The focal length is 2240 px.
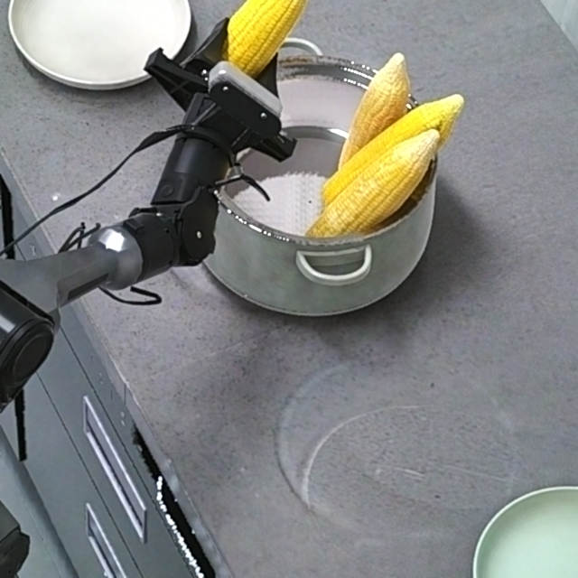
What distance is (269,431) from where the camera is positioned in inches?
86.07

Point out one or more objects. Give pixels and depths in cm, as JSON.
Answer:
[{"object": "yellow corn", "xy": [365, 207], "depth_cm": 218.2}]

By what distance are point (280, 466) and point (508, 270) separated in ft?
1.118

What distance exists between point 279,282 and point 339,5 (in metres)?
0.452

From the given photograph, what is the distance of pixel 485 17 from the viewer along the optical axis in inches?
99.44

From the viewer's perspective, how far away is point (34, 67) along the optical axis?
244.1 cm

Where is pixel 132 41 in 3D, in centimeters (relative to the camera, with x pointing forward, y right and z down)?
(246.6, -17.2, -27.2)

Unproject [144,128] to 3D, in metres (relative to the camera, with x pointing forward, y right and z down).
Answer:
(2.400, -0.155, -0.172)

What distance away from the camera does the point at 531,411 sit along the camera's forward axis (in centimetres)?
221.9

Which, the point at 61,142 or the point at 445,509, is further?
the point at 61,142

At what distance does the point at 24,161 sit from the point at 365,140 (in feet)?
1.233

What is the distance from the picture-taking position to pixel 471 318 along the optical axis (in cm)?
228.1

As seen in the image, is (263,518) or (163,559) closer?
(263,518)

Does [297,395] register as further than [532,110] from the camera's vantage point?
No

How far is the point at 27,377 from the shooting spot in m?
1.832

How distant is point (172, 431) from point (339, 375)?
17.8 cm

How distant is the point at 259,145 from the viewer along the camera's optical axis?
213.0 cm

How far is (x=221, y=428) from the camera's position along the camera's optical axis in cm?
218.5
